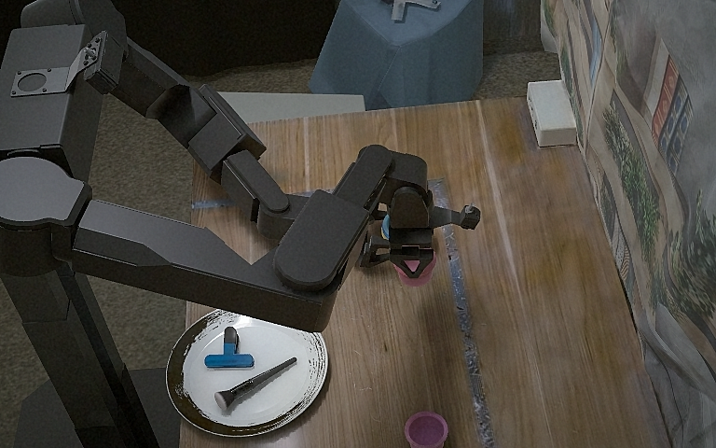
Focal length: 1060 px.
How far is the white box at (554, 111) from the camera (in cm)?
199.4
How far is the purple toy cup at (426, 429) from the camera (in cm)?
156.6
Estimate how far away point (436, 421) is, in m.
1.610
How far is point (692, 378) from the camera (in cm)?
148.8
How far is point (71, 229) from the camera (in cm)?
132.5
